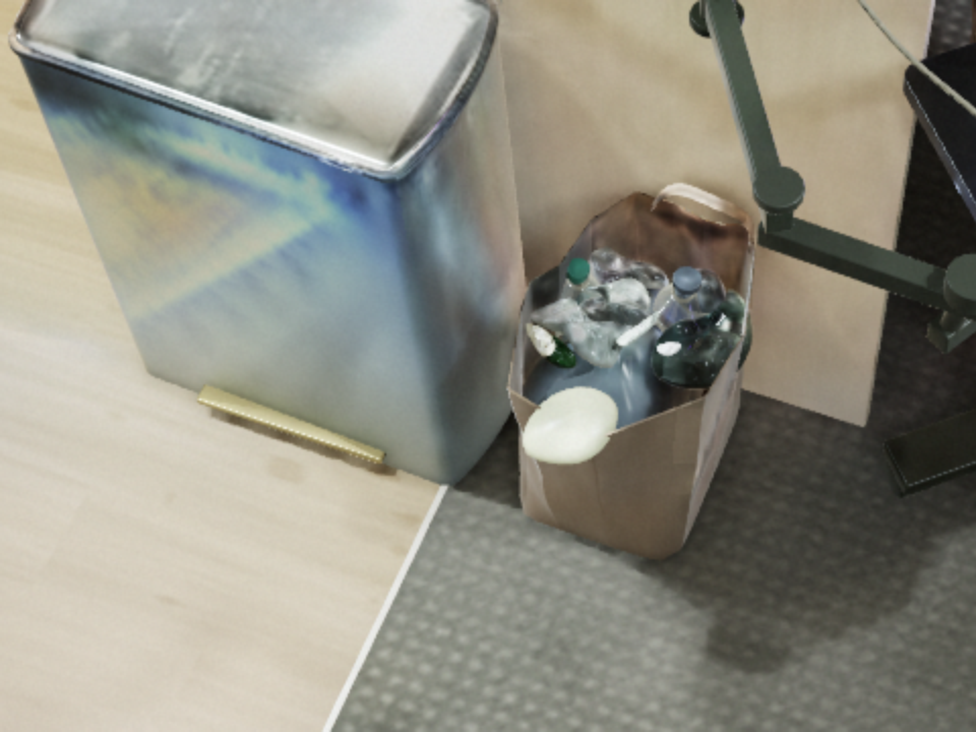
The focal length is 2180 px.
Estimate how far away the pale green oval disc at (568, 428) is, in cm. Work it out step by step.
Actual size ≈ 9.9 cm
Opposite edges: (538, 459), (603, 394)
Size in pixels = sqrt((603 - 538)^2 + (459 - 394)^2) = 92 px
Distance = focal length * actual size / size in pixels = 2180 * 9.9 / 92 = 234.6 cm
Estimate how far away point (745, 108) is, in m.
1.529
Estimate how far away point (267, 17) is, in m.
2.275
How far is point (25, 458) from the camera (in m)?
2.773
